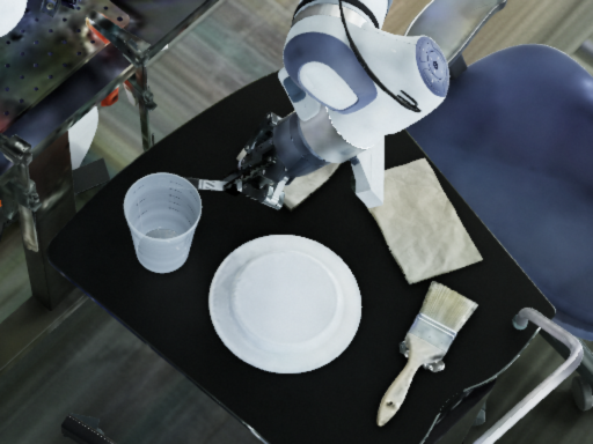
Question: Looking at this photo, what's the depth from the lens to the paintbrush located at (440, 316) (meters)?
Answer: Roughly 1.66 m.

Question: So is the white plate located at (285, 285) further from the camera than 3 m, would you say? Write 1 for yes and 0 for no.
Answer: 0

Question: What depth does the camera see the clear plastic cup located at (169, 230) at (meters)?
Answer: Roughly 1.69 m.

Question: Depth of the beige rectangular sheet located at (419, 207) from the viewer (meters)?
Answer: Roughly 1.74 m.

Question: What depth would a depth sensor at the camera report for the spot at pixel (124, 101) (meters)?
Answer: Roughly 2.61 m.

